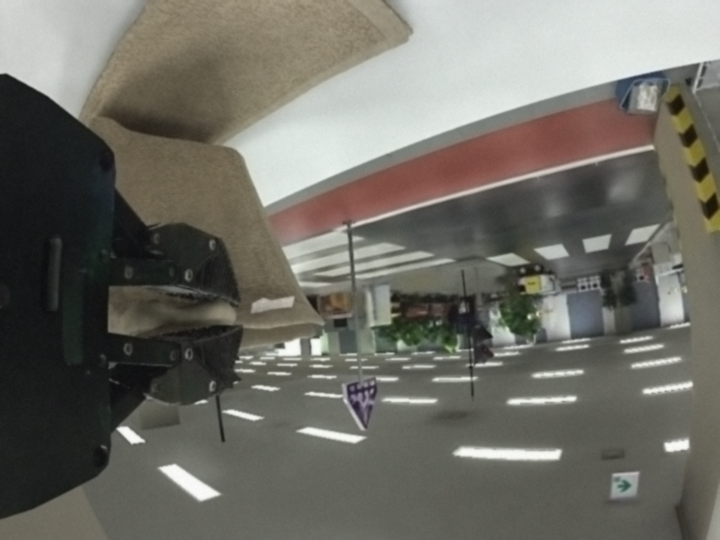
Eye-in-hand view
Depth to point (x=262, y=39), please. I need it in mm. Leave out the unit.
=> 218
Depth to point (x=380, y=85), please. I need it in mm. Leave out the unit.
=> 310
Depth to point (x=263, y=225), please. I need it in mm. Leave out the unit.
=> 289
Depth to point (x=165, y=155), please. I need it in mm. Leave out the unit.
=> 255
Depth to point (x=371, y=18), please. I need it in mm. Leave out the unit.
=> 208
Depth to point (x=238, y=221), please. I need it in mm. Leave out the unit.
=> 267
